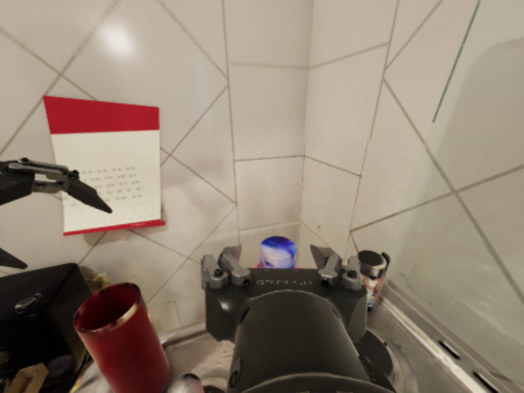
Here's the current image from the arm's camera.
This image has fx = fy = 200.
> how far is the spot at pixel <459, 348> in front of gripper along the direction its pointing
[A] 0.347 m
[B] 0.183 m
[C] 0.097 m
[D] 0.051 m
[D] 0.051 m
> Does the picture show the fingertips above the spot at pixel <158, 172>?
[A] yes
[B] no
[B] no
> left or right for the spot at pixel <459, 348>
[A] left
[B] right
[B] right
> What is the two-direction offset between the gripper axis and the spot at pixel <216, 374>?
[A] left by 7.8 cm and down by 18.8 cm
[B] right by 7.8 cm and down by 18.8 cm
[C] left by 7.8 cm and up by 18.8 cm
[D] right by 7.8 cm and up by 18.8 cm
[A] left by 7.8 cm and down by 18.8 cm
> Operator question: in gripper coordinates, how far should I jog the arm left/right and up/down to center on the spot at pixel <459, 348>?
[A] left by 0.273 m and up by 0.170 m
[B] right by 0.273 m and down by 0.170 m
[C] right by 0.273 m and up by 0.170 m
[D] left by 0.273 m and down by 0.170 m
[B] right by 0.273 m and down by 0.170 m
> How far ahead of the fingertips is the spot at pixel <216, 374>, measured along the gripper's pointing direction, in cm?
2.2 cm
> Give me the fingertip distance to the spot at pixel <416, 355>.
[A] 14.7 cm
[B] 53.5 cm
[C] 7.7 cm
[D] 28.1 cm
[D] 28.1 cm
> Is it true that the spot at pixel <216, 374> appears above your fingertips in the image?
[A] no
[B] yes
[A] no
